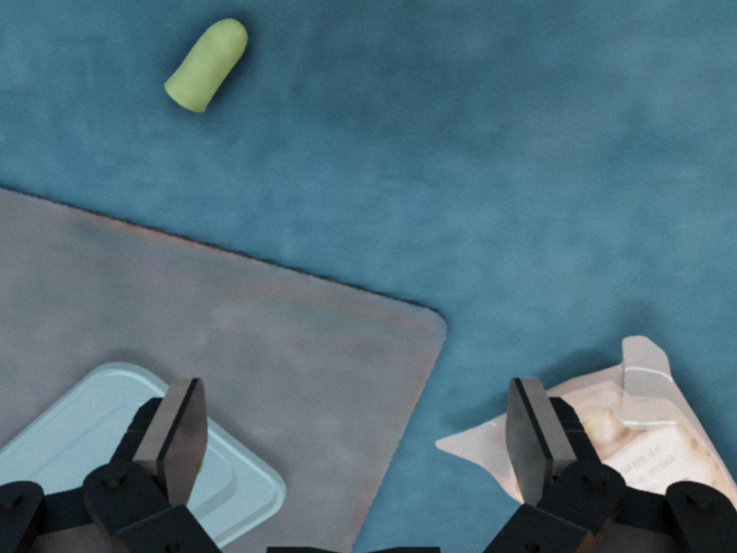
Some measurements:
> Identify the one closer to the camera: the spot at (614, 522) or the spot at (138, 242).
The spot at (614, 522)
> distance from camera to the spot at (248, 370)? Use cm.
~31.9 centimeters
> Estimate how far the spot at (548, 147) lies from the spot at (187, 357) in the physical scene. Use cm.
~18.2 centimeters
